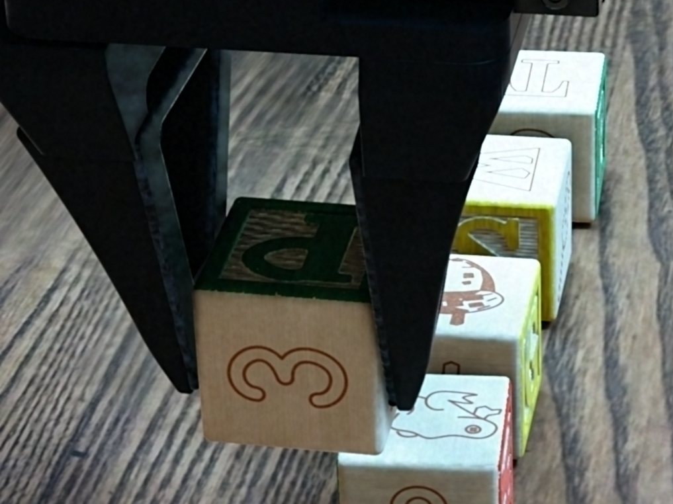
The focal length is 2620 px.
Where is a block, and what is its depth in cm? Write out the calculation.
Pixel: (269, 283)
Edge pixels: (281, 199), (302, 448)
Size in the image = sqrt((302 - 281)^2 + (448 - 199)^2) = 250 px
Actual size: about 4.1 cm
Distance = focal length * actual size / size in the image = 2620 * 4.1 / 250 = 43.0 cm
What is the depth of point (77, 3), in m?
0.36
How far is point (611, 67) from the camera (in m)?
0.68
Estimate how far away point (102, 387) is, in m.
0.55
